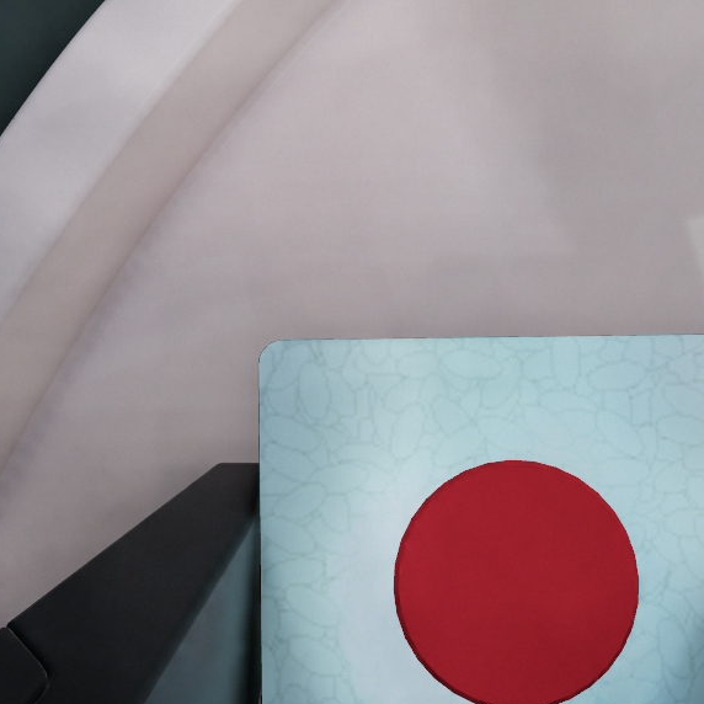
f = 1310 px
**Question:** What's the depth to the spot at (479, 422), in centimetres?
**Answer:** 9.9

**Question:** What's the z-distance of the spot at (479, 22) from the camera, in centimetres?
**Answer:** 15.9

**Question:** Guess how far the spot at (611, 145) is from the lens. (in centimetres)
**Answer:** 15.5

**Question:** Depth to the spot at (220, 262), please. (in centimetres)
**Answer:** 15.2

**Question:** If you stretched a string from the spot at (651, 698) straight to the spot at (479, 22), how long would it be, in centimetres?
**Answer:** 9.1

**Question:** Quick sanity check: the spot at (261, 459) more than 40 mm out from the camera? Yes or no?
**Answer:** yes

